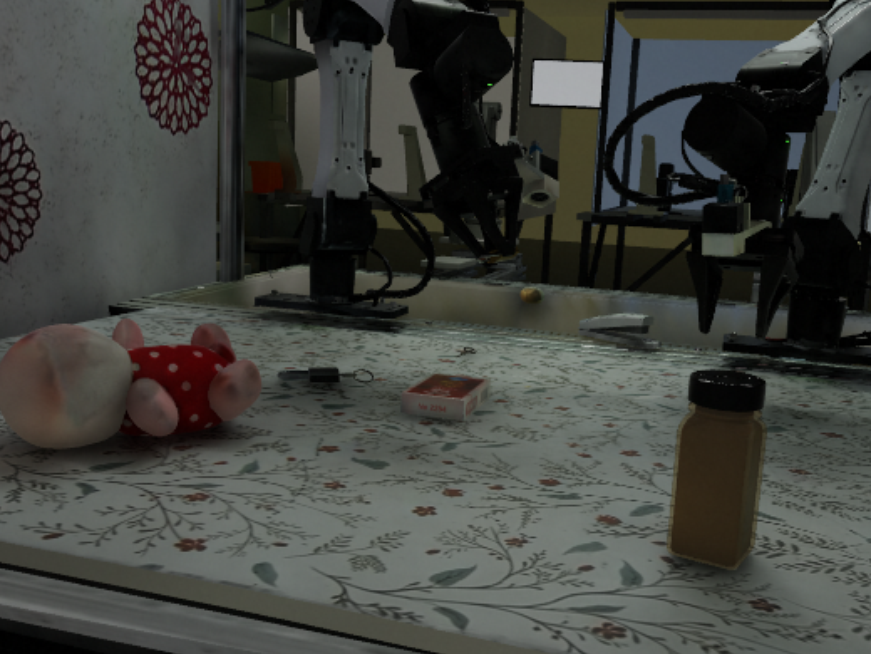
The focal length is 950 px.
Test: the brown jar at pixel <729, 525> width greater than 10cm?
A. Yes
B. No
B. No
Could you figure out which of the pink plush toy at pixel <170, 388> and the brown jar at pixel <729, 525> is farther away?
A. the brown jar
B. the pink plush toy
B. the pink plush toy
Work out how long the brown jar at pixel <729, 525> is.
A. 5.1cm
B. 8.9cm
B. 8.9cm
